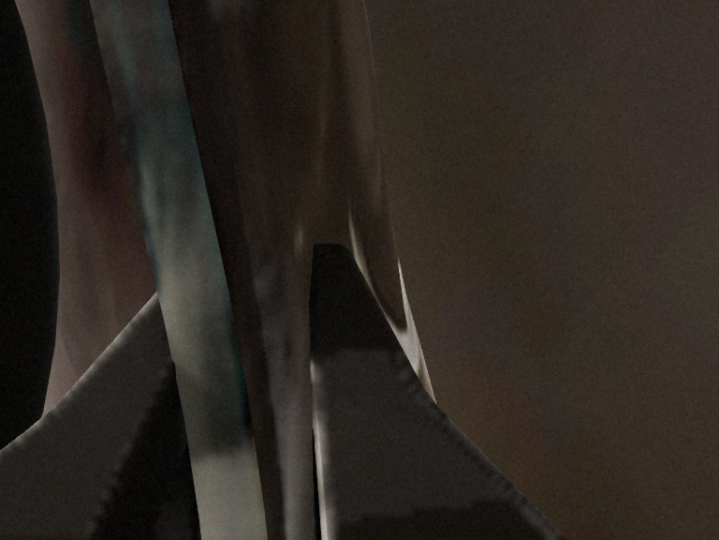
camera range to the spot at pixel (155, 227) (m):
0.08
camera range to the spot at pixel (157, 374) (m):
0.09
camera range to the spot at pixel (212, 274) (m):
0.08
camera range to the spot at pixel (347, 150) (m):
0.13
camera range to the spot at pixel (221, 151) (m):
0.08
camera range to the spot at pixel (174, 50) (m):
0.08
